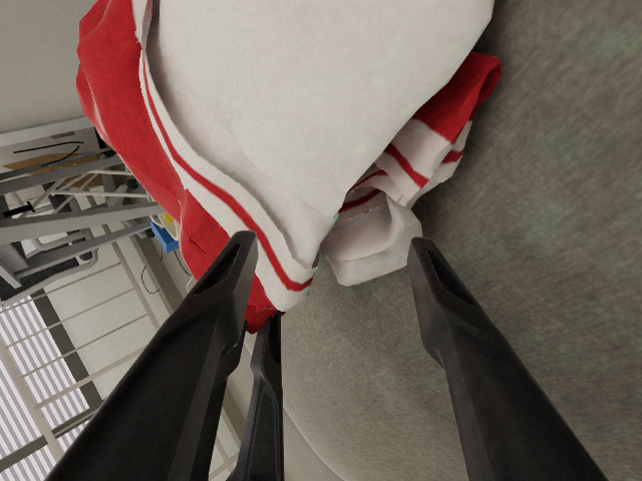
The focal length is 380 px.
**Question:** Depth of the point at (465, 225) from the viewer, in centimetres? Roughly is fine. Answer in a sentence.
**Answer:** Measured from the camera, the point at (465, 225) is 14 centimetres away.

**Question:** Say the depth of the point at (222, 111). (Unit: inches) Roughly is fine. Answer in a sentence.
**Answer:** The distance from the camera to the point at (222, 111) is 5 inches.

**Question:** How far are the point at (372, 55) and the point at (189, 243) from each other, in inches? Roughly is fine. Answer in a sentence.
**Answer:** A string stretched from the point at (372, 55) to the point at (189, 243) would measure 4 inches.

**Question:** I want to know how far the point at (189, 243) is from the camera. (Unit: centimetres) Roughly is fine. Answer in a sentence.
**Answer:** The camera is separated from the point at (189, 243) by 15 centimetres.

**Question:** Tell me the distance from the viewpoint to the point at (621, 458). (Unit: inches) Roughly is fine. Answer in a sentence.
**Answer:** The point at (621, 458) sits 6 inches from the camera.

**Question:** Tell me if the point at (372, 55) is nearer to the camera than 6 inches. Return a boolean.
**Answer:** true

